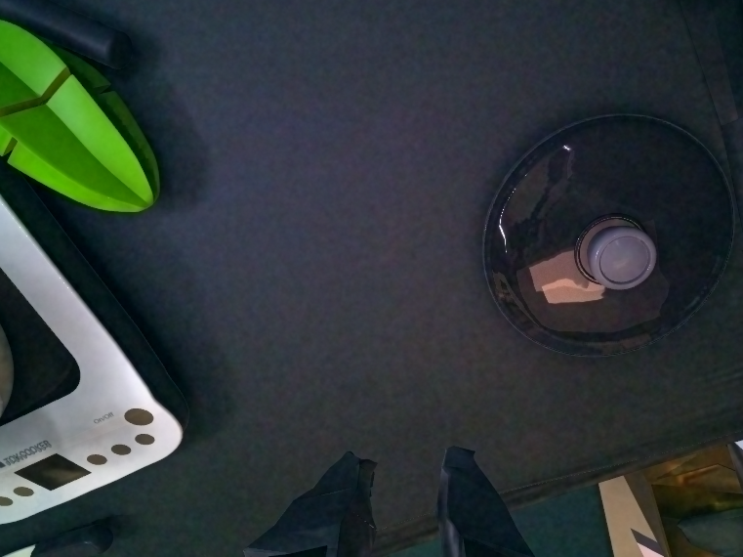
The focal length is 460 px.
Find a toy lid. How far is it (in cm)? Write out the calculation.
Location: (567, 246)
Edge pixels: (483, 235), (733, 235)
Apparent span = 733 - 483 = 250 px
Real span ≈ 11.2 cm
Depth = focal length * real span / apparent span = 460 * 11.2 / 250 = 20.6 cm
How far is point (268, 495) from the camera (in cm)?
27.5
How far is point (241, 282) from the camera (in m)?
0.231
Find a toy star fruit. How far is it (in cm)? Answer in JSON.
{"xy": [75, 141], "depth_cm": 17.9}
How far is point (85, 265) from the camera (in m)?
0.210
